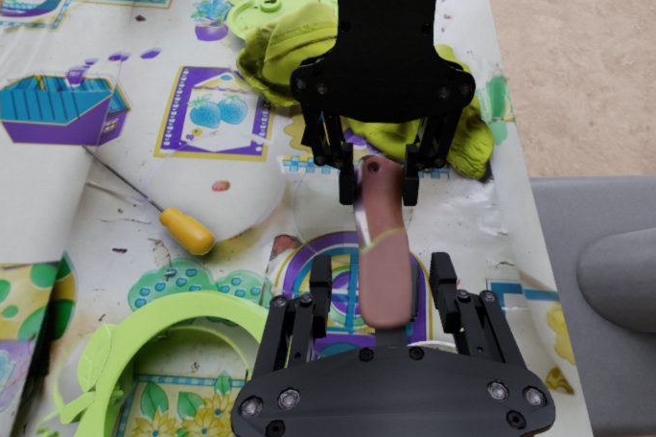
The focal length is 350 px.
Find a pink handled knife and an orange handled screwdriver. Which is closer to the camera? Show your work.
Pink handled knife: pixel (384, 229), depth ~ 20.3 cm
Orange handled screwdriver: pixel (170, 218), depth ~ 32.9 cm
Compare the depths: 20.3 < 32.9
Answer: pink handled knife
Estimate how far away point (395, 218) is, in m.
0.205
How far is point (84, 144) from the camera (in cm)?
37.5
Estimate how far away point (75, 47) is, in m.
0.421
